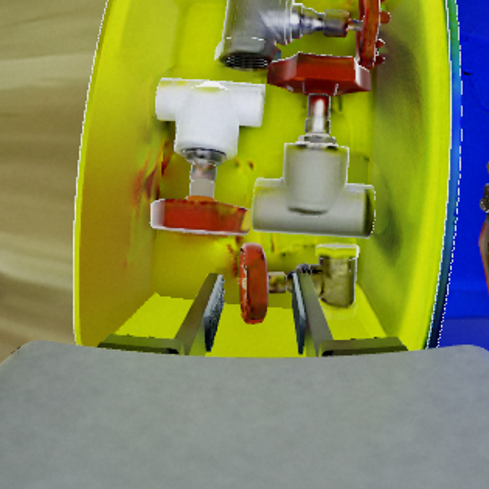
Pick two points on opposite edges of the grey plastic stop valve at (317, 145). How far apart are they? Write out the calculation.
True size ≈ 10.2 cm
Edges: (312, 235), (323, 54)
Apparent size = √((323 - 312)² + (235 - 54)²) = 181 px
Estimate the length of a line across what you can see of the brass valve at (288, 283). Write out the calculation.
True size ≈ 7.0 cm
Edges: (239, 283), (355, 283)
Apparent size = 355 - 239 = 116 px
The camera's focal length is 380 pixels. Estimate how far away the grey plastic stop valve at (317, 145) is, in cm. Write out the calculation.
Depth = focal length · true size / apparent size = 380 · 10.2 / 181 = 21.4 cm
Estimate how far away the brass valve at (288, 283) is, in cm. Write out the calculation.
Depth = focal length · true size / apparent size = 380 · 7.0 / 116 = 22.9 cm
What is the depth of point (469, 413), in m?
0.065
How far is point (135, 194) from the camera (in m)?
0.215
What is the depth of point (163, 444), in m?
0.060
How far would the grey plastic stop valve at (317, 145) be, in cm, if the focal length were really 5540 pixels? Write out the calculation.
Depth = focal length · true size / apparent size = 5540 · 10.2 / 181 = 312.2 cm
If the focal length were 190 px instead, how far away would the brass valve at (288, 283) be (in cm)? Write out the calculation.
Depth = focal length · true size / apparent size = 190 · 7.0 / 116 = 11.5 cm
